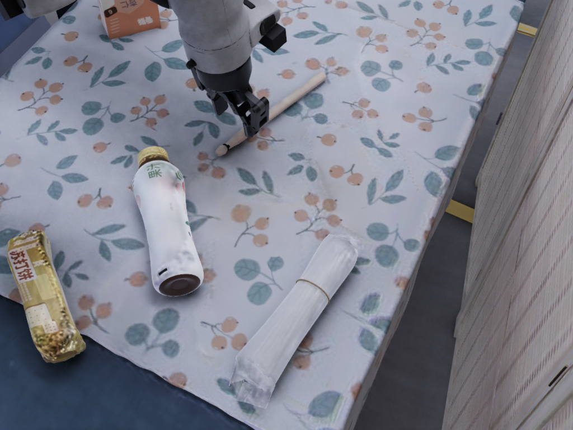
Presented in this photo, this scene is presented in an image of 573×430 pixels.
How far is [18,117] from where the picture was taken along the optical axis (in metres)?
1.09

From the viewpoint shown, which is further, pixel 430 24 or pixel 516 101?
pixel 516 101

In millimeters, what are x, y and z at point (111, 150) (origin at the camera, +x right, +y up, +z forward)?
(-264, 97, 1062)

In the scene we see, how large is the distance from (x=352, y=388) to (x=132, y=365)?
0.887 ft

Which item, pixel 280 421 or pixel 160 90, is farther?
pixel 160 90

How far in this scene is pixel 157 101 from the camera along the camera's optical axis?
1.12 m

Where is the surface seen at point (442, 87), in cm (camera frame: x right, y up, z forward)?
(25.6, 20.9, 115.9)

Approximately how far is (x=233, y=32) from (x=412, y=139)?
37.2cm

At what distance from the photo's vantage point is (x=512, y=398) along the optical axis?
96.1 cm

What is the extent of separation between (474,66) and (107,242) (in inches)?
26.35

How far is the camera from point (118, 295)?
3.018 feet

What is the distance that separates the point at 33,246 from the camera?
893 mm

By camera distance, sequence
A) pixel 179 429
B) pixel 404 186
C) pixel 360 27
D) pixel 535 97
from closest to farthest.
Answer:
pixel 179 429 < pixel 404 186 < pixel 360 27 < pixel 535 97

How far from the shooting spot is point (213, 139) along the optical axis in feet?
3.54

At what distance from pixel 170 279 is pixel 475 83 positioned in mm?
617

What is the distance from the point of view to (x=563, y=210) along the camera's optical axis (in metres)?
0.94

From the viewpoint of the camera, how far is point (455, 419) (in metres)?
1.40
